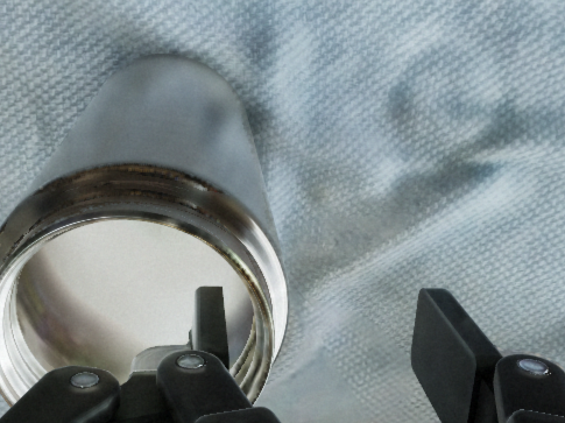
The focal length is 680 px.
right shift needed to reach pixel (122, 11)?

no

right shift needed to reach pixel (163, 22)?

no

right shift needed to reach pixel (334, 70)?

yes

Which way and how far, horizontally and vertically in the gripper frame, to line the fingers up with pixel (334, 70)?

3.9 cm to the right, 4.2 cm up

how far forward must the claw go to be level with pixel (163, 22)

around 19.1 cm

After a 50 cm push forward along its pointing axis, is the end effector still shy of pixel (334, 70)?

no

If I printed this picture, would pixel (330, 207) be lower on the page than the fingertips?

no

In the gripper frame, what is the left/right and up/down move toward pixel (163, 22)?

4.8 cm to the left, 6.6 cm up

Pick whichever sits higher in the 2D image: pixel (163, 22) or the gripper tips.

pixel (163, 22)

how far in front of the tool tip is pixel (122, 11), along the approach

around 19.1 cm

